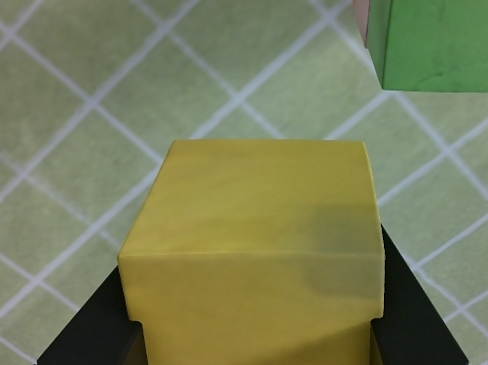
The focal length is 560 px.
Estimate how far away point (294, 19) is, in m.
0.213
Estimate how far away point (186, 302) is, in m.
0.073
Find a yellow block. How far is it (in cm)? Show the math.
Pixel: (287, 285)
Edges: (118, 269), (384, 269)
Apparent size = 384 - 118 = 266 px
Real size ≈ 3.4 cm
Depth = focal length · real size / apparent size = 560 · 3.4 / 266 = 7.2 cm
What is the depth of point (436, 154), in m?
0.241
